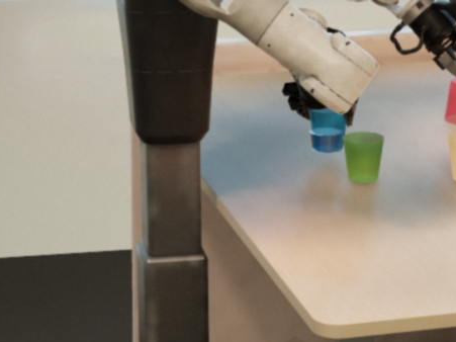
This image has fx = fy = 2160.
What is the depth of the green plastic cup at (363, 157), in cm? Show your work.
Real size: about 6.6 cm
Edges: (345, 157), (381, 157)
Size in pixels = 381 - 345 = 36 px
Distance = focal length * real size / size in pixels = 2160 * 6.6 / 36 = 396.0 cm
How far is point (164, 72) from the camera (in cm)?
379.9
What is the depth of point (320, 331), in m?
3.376
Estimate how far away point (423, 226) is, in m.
3.808
